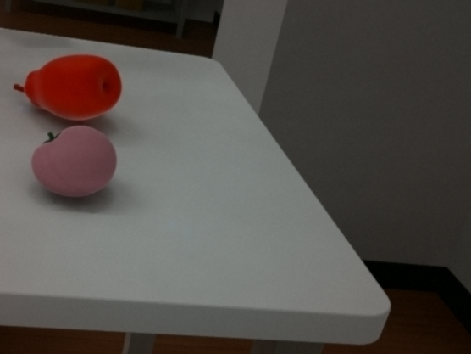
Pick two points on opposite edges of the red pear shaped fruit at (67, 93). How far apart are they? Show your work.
Actual size ≈ 5.8 cm
Endpoints: (67, 55), (67, 118)
Size in the image = 118 - 55 = 63 px
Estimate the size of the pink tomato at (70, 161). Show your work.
Actual size ≈ 6.5 cm
Endpoints: (31, 161), (116, 161)
Size in the image = 116 - 31 = 85 px
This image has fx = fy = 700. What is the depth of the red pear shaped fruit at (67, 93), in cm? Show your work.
Distance = focal length * actual size / size in the image = 700 * 5.8 / 63 = 64.4 cm
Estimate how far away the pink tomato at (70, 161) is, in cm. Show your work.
Distance = focal length * actual size / size in the image = 700 * 6.5 / 85 = 53.5 cm
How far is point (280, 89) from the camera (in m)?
1.680
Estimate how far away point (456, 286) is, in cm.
194.7
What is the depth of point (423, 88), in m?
1.736
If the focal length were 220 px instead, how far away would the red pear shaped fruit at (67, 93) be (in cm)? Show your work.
Distance = focal length * actual size / size in the image = 220 * 5.8 / 63 = 20.3 cm
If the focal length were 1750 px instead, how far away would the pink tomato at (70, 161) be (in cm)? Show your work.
Distance = focal length * actual size / size in the image = 1750 * 6.5 / 85 = 133.8 cm
